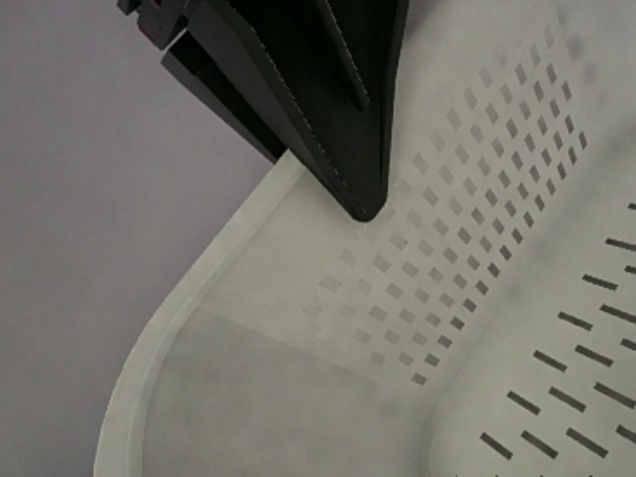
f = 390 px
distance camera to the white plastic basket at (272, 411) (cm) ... 12.1
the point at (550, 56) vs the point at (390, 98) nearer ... point at (390, 98)
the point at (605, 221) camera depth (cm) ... 17.3
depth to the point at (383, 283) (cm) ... 14.0
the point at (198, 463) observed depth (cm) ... 9.7
